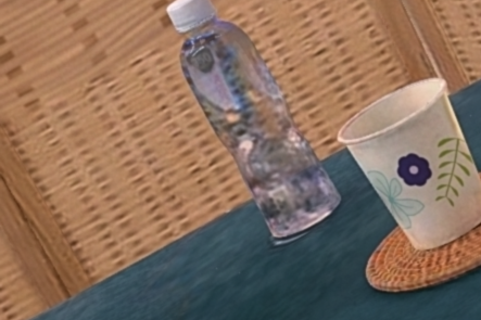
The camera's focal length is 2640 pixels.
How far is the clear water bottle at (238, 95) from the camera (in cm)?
175.2
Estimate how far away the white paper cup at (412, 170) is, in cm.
155.3
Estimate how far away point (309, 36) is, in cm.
222.3
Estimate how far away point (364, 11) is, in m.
2.231
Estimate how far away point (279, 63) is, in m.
2.219
